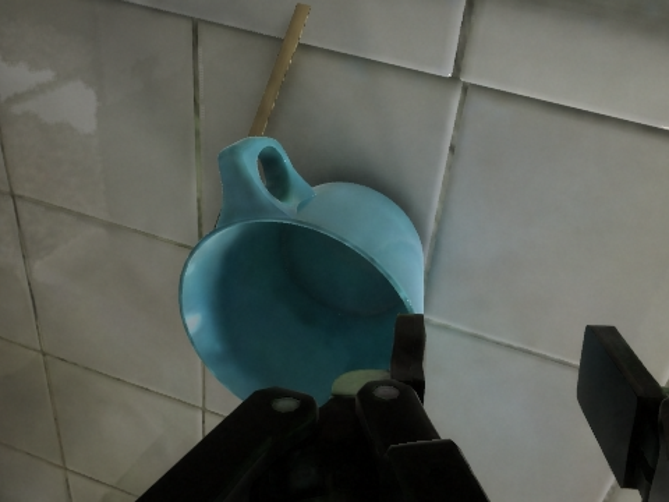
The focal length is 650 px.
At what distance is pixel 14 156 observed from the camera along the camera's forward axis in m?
0.340

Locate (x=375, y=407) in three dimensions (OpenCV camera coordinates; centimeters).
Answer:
(0.7, 2.8, 11.6)

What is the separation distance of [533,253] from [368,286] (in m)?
0.075

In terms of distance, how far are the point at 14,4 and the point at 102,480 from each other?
32.1 cm

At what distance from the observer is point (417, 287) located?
237mm

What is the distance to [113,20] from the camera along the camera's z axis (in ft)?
0.917

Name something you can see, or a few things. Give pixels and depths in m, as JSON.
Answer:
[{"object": "thin wooden stick", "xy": [293, 38], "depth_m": 0.252}]

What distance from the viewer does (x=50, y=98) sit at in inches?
12.30

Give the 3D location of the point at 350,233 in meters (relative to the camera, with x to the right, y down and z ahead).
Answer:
(0.006, -0.006, 0.220)

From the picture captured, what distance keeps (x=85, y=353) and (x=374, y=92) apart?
0.253 m

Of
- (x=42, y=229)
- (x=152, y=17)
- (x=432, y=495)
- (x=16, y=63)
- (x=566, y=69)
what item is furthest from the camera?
(x=42, y=229)

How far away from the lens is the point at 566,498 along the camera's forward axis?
0.322 m

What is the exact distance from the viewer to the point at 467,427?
322mm

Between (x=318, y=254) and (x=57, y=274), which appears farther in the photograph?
(x=57, y=274)

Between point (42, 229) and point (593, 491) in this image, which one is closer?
point (593, 491)

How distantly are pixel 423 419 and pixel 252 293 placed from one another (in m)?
0.183

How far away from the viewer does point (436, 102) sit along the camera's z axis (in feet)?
0.808

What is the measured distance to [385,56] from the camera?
0.799 feet
